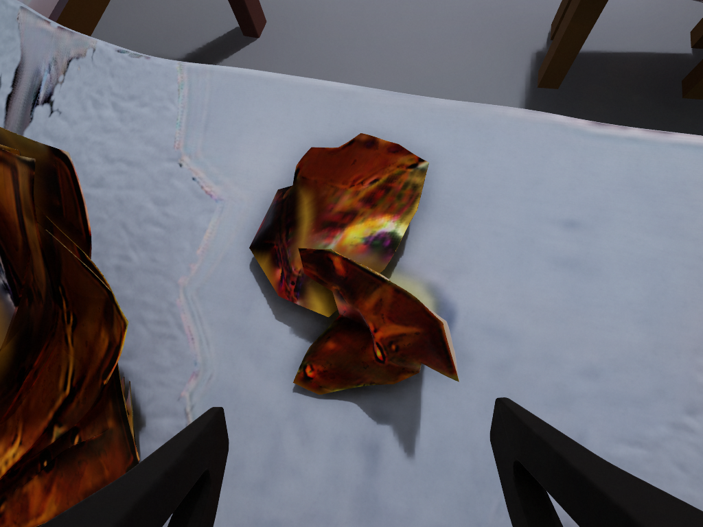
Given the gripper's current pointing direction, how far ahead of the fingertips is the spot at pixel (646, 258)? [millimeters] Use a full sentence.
Looking down the gripper's axis, the fingertips are behind the spot at pixel (646, 258) by 105 mm.
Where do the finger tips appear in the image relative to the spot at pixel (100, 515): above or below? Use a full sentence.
The finger tips appear above the spot at pixel (100, 515) in the image.
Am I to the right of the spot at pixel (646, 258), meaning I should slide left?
Nope.
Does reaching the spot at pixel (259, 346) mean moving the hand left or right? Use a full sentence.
Relative to the gripper, the spot at pixel (259, 346) is on the left.
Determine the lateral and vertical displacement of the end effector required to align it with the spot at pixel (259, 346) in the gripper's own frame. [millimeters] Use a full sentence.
The alignment correction needed for the spot at pixel (259, 346) in the gripper's frame is 48 mm left and 42 mm down.
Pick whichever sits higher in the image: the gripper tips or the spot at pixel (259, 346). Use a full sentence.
In the image, the spot at pixel (259, 346) appears higher than the gripper tips.
